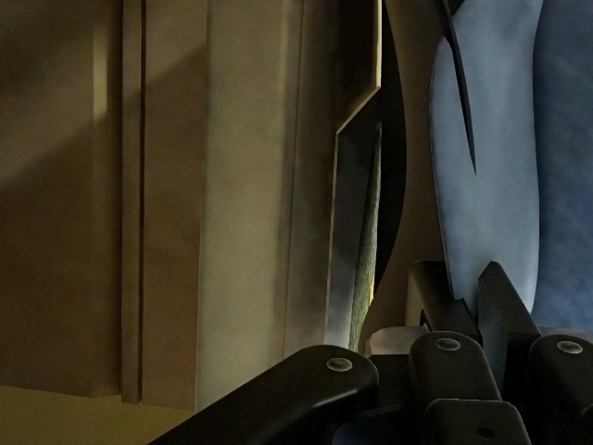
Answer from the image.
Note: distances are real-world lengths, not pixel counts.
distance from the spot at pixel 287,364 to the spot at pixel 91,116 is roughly 49.0 cm
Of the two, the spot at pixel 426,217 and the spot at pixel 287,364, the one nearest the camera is the spot at pixel 287,364.
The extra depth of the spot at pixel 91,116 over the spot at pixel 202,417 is 47.0 cm.
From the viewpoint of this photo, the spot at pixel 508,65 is 18.7 cm away.
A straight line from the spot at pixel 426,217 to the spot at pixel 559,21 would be 6.2 cm long.
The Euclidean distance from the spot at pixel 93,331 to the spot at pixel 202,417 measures 52.9 cm.
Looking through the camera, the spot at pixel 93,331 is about 60.9 cm away.
